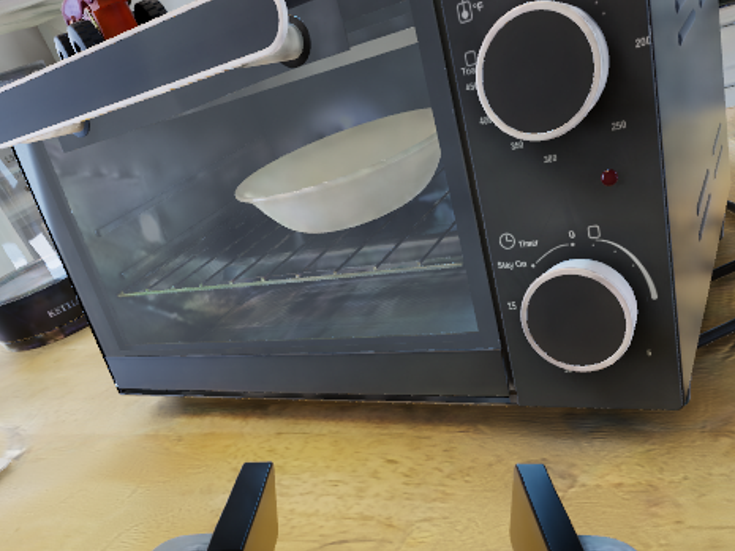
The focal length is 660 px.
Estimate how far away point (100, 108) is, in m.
0.291
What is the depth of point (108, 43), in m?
0.273
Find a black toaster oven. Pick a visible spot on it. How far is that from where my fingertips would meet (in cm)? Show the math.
Where the fingertips would meet: at (392, 487), depth ≈ 16.6 cm
Black toaster oven: at (522, 103), depth ≈ 22.2 cm
Forward = object depth - fingertip depth = 22.2 - 16.6 = 5.6 cm
Right of the fingertips ≈ 4.4 cm
Down from the fingertips ≈ -11.8 cm
Straight-line distance = √(forward² + right² + down²) = √(5.6² + 4.4² + (-11.8)²) = 13.8 cm
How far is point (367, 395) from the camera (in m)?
0.346
